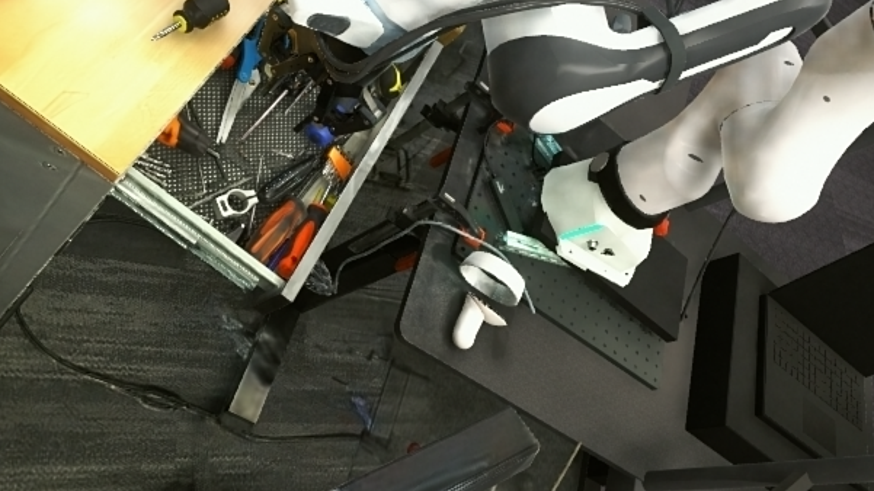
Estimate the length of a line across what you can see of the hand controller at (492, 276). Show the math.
Physical size: about 9.2 cm
Endpoints: (465, 258), (522, 296)
Size in pixels = sqrt((522 - 465)^2 + (296 - 258)^2) = 69 px
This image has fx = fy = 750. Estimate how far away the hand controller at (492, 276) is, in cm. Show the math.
Distance from the camera = focal length * physical size / size in pixels = 750 * 9.2 / 69 = 100.0 cm
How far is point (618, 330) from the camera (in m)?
1.229
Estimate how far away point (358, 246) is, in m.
1.210
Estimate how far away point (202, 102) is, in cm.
89.9
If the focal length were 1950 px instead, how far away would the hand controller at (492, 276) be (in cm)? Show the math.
Distance from the camera = focal length * physical size / size in pixels = 1950 * 9.2 / 69 = 260.0 cm
